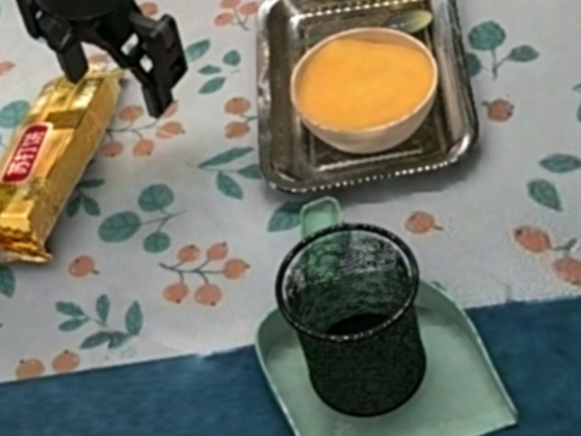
Operator: Need the farther of the black mesh pen holder @ (380, 384) and the surface at (376, 62) from the camera.
Robot: the surface at (376, 62)
Operator: Determine the additional camera distance of the surface at (245, 87) over the green dustpan @ (442, 414). Measure in millimetres.
Robot: 240 millimeters
Operator: Estimate depth: the surface at (352, 136). Measure in millimetres.
Robot: 864 millimeters
Operator: How far from the camera would you say the surface at (374, 36) is in millimetres?
Robot: 933 millimeters
Operator: The gold biscuit package @ (58, 109): less than 2000 millimeters from camera? (yes/no)
Robot: yes
Operator: I need to know if the surface at (296, 378) is closer than 1000 millimeters to the camera. (yes/no)
Robot: yes
